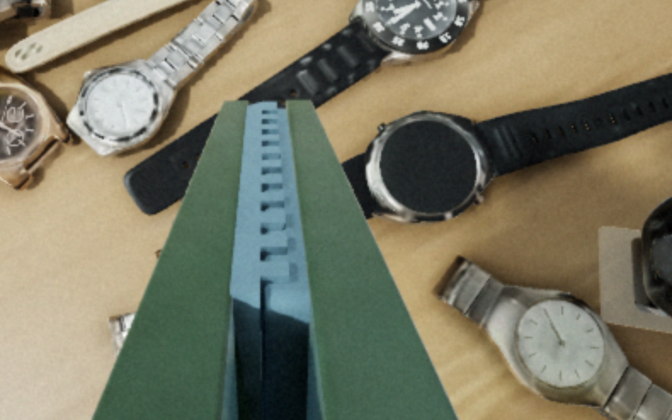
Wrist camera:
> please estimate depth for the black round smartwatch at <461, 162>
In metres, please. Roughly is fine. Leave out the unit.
0.24
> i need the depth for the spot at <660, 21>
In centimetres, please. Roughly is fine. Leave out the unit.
28
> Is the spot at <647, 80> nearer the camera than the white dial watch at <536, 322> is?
no
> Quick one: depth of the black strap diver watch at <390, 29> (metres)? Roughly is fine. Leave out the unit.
0.25
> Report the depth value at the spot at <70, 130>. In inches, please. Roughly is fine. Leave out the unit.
9
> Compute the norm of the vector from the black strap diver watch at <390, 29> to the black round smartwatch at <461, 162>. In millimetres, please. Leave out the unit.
64
